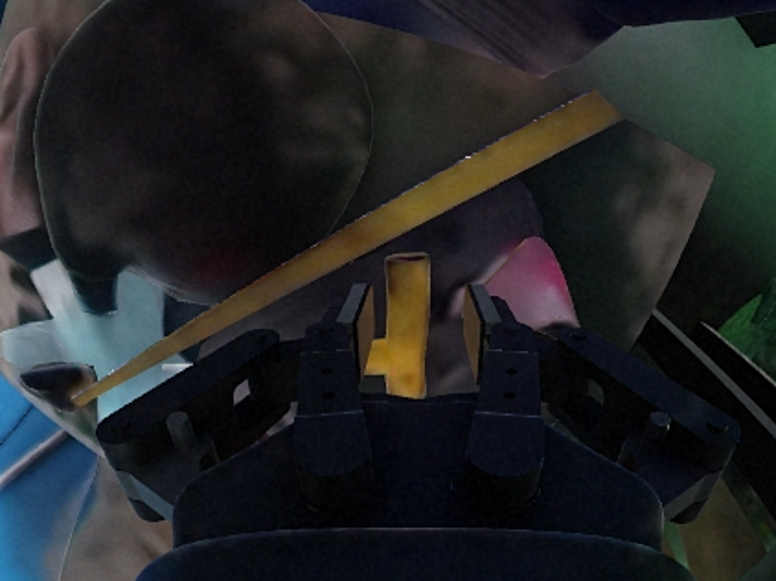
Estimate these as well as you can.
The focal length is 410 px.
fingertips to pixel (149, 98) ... Left: 0.123 meters / up: 0.089 meters / forward: 0.024 meters.
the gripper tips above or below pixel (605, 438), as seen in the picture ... Above.
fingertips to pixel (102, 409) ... Left: 0.238 meters / down: 0.119 meters / forward: 0.051 meters.
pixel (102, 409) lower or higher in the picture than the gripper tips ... Lower.
